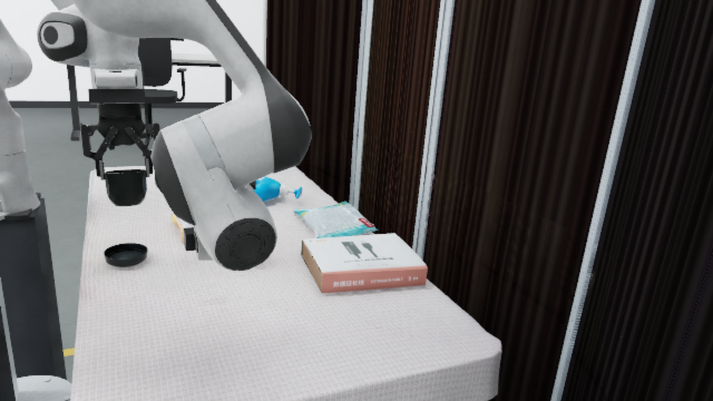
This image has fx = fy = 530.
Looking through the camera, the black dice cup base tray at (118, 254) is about 1080 mm away.
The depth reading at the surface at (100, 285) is 965 mm.
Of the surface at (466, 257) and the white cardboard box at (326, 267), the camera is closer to the white cardboard box at (326, 267).
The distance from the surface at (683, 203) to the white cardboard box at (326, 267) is 590 mm.
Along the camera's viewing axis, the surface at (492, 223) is 1210 mm out.
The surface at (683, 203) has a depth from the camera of 667 mm.
